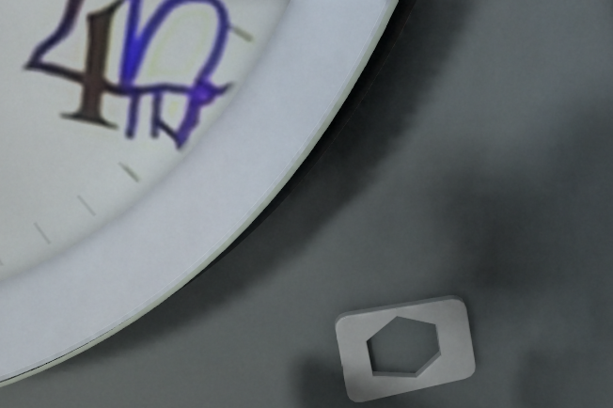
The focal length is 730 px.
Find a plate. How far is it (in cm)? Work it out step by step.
Position in the image: (454, 349)
Edges: (340, 359), (470, 335)
Apparent size = √((470 - 340)² + (359 - 335)²) = 132 px
Physical size ≈ 3.0 cm
Depth = focal length × physical size / apparent size = 730 × 3.0 / 132 = 16.6 cm
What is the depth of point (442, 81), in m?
0.144
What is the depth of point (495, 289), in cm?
16.5
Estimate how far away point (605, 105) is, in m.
0.147
